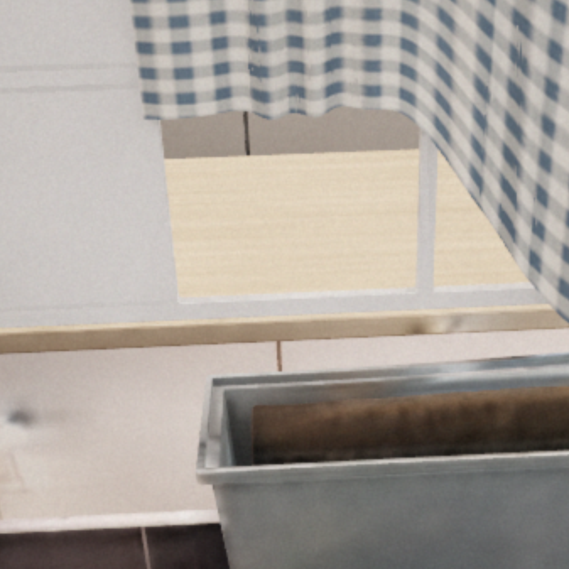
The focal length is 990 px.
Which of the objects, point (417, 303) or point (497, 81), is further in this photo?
point (417, 303)

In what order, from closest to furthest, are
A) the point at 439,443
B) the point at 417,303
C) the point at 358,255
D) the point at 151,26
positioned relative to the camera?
1. the point at 151,26
2. the point at 417,303
3. the point at 439,443
4. the point at 358,255

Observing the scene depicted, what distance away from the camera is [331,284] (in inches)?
34.73

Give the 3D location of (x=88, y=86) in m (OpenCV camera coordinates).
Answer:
(-0.085, -0.086, 0.441)

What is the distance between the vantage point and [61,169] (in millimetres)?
458

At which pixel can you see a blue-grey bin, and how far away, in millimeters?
(287, 552), 517 millimeters

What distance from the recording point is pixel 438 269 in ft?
2.96

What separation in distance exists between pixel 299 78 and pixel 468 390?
8.90 inches

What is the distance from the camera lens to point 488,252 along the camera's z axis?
93.0 centimetres

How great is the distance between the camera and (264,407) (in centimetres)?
55.8

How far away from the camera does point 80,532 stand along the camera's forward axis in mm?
552

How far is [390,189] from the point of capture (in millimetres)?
1084

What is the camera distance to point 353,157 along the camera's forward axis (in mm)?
1181

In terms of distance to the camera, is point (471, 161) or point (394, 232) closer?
point (471, 161)

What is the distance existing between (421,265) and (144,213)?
135mm

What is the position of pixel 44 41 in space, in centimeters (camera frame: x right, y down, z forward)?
(-10.2, -10.3, 43.3)

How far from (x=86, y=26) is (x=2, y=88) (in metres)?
0.05

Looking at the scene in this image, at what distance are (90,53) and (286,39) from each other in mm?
84
